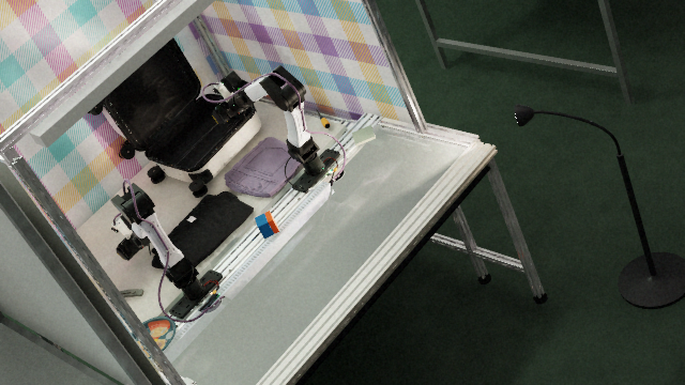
Q: depth of the folded black shirt located at (222, 206)
Use feet. Roughly is fine. Reply in plain English.
A: Seen from the camera, the folded black shirt located at (222, 206) lies at a depth of 13 feet.
Q: Quick one: depth of the folded purple trousers located at (246, 172) in feet? Roughly is fine. Reply in plain English.
A: Seen from the camera, the folded purple trousers located at (246, 172) lie at a depth of 13 feet.
Q: What's the depth to the spot at (221, 214) in feet? Roughly is fine. Reply in plain English.
A: Seen from the camera, the spot at (221, 214) lies at a depth of 13 feet.
Q: Tell me the distance from the camera to the spot at (66, 149). Use feet. Roughly is fine. Reply in plain English.
A: The distance from the camera to the spot at (66, 149) comes out to 13 feet.
Q: So is the spot at (165, 182) further from the camera than 6 feet, would you say?
A: Yep.
Q: The spot at (681, 205) is less than 30 feet from camera, true?
A: Yep.
Q: Quick one: depth of the spot at (355, 72) in feet? Roughly is fine. Reply in plain English.
A: The spot at (355, 72) has a depth from the camera of 13 feet.
Q: So how far away from us is the spot at (460, 360) in this picture in feet? Roughly is fine. Reply in plain English.
A: Measured from the camera, the spot at (460, 360) is 13 feet away.
